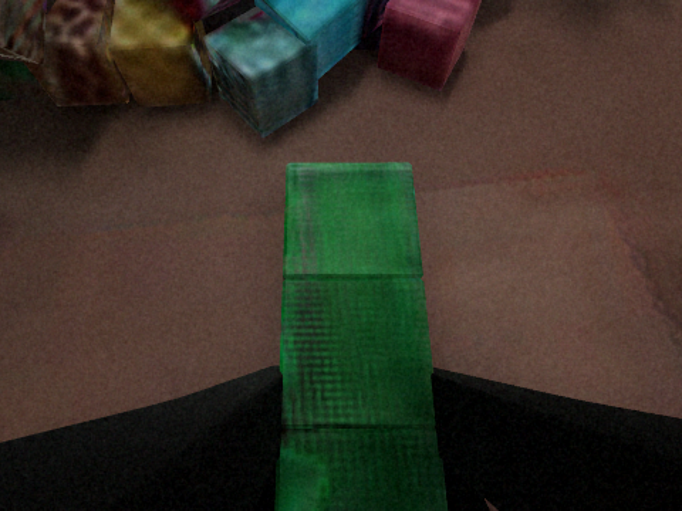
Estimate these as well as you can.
I want to know how far the loose cube seen at (289, 81) is from the camera. Report lengths in inches.
Answer:
Approximately 4.2 in.
From where the camera stands, is the green block seen at (368, 420) or pixel (274, 37) closer?
Answer:
The green block seen at (368, 420).
What depth does the camera see pixel (675, 36) at? Report lengths in inches.
Answer:
Approximately 5.4 in.
Pixel (331, 168) further away than pixel (100, 250)? True or false?
Answer:
False.
